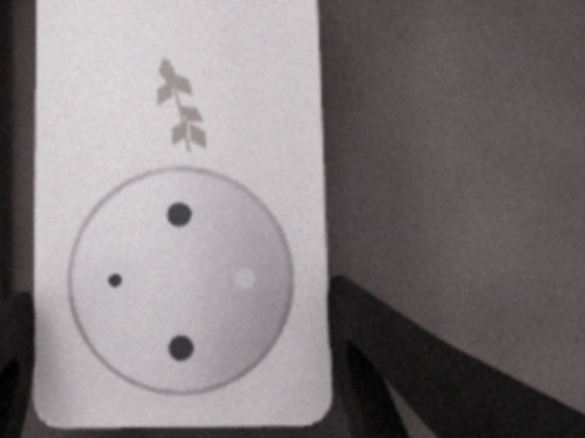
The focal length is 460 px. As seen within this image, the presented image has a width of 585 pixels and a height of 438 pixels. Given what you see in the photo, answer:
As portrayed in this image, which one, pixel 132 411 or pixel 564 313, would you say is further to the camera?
pixel 564 313

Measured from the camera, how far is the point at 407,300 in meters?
0.168

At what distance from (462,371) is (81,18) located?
0.109m

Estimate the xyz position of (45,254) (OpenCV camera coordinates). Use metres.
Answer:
(-0.061, 0.008, 0.102)

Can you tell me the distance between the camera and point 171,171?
0.108 m

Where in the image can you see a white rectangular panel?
(194,224)

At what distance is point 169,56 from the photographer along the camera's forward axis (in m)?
0.110

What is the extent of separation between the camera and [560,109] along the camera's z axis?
7.05 inches

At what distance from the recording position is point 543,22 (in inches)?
7.02

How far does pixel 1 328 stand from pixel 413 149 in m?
0.137

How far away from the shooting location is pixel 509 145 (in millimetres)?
175

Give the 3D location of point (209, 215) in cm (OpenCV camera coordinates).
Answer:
(-2.2, -0.1, 11.0)

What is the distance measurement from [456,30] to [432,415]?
0.138m

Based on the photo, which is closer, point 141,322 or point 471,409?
point 471,409

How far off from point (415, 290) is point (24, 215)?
13.4 centimetres

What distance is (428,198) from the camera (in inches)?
6.68

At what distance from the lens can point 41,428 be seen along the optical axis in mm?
142
